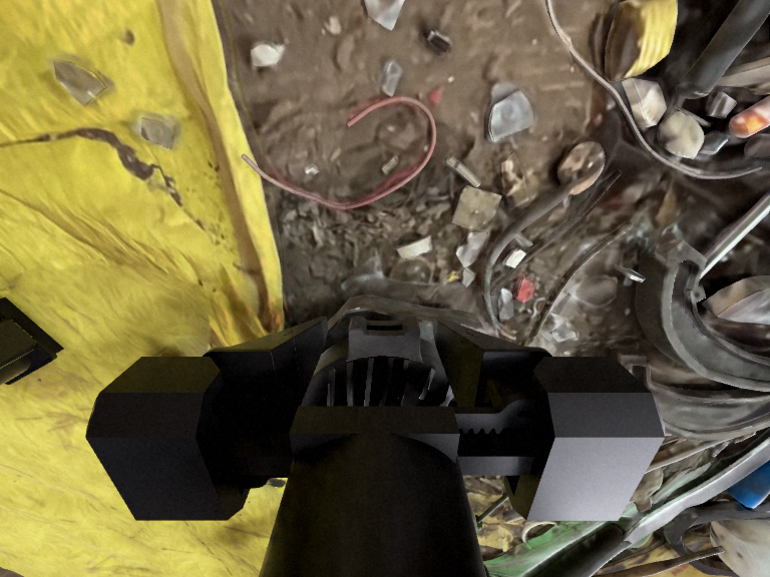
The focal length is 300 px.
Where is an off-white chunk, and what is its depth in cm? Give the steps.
Pixel: (647, 114)
Opposite edges: (638, 79), (655, 125)
Size in pixels = √((655 - 638)² + (125 - 79)²) = 49 px
Physical size ≈ 3.0 cm
Depth = focal length · physical size / size in pixels = 300 · 3.0 / 49 = 18.4 cm
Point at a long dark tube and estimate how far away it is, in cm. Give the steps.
Pixel: (751, 20)
Opposite edges: (712, 39), (736, 57)
Size in pixels = √((736 - 712)² + (57 - 39)²) = 30 px
Physical size ≈ 1.6 cm
Depth = focal length · physical size / size in pixels = 300 · 1.6 / 30 = 16.0 cm
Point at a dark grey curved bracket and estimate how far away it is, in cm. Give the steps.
Pixel: (674, 331)
Opposite edges: (649, 253), (732, 385)
Size in pixels = √((732 - 649)² + (385 - 253)²) = 156 px
Physical size ≈ 11.2 cm
Depth = focal length · physical size / size in pixels = 300 · 11.2 / 156 = 21.5 cm
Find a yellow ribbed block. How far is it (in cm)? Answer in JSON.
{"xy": [636, 23], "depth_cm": 16.8}
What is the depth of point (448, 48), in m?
0.173
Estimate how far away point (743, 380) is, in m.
0.213
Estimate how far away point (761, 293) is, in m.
0.199
